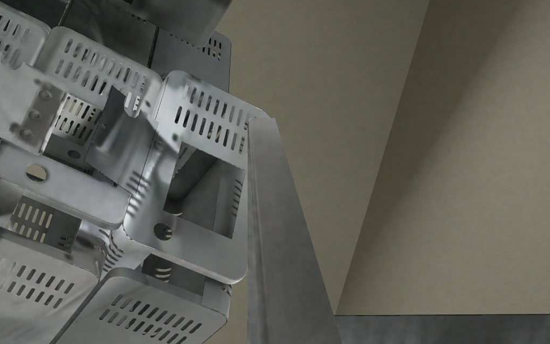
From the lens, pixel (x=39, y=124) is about 54.2 centimeters away.
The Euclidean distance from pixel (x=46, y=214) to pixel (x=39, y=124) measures 27.9 centimeters.
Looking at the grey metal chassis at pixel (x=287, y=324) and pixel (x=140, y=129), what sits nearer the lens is the grey metal chassis at pixel (x=287, y=324).
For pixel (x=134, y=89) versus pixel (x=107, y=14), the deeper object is pixel (x=107, y=14).
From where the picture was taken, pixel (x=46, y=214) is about 79.5 centimeters away.
